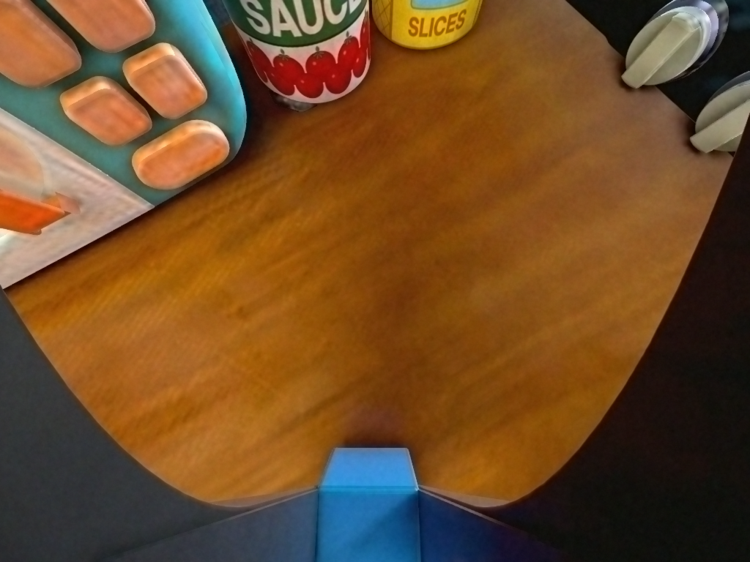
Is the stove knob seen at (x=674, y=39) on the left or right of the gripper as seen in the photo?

right

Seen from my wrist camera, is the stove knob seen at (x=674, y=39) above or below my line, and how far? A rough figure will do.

up: 18 centimeters

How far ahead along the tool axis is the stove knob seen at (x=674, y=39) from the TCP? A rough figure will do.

about 5 centimeters

